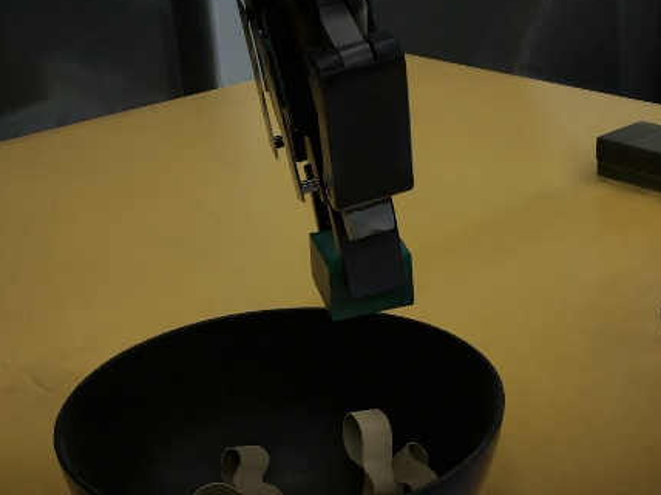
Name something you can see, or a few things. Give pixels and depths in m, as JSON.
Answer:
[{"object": "rubber band", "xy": [241, 464], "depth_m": 0.530}]

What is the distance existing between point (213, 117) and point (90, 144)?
117mm

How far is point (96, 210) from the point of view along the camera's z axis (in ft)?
3.04

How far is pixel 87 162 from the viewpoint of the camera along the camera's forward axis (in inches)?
41.14

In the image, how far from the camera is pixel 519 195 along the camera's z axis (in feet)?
2.90

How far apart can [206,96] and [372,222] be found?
2.708 feet

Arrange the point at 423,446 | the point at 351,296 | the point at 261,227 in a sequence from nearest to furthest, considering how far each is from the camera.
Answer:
the point at 351,296, the point at 423,446, the point at 261,227

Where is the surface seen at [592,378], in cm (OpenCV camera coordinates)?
(12.9, 6.5, 62.1)

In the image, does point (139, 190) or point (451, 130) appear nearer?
point (139, 190)

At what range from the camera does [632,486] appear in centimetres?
52.9

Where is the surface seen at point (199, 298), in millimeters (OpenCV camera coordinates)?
(-78, 30, 758)

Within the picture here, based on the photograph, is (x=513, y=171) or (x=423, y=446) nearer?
(x=423, y=446)

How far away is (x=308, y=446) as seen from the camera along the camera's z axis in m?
0.56

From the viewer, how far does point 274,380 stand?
1.853 ft

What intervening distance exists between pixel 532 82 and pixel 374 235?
2.540ft

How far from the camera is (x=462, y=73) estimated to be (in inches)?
48.53

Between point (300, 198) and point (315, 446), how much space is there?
170mm

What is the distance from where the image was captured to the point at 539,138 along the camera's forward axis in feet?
3.31
